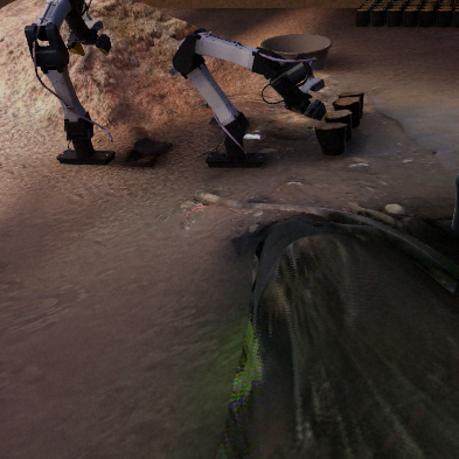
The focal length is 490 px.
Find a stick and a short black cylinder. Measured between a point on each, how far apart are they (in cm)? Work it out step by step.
Stick: pixel (353, 208), depth: about 126.7 cm
Short black cylinder: pixel (327, 132), depth: about 164.0 cm
Difference across the image: about 24.7 cm
Depth difference = 164.0 - 126.7 = 37.3 cm
Distance = sqrt(difference across the image^2 + depth difference^2) = sqrt(24.7^2 + 37.3^2) = 44.7 cm
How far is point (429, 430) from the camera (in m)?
0.788
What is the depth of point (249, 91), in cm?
232.0
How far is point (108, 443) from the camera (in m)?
0.818
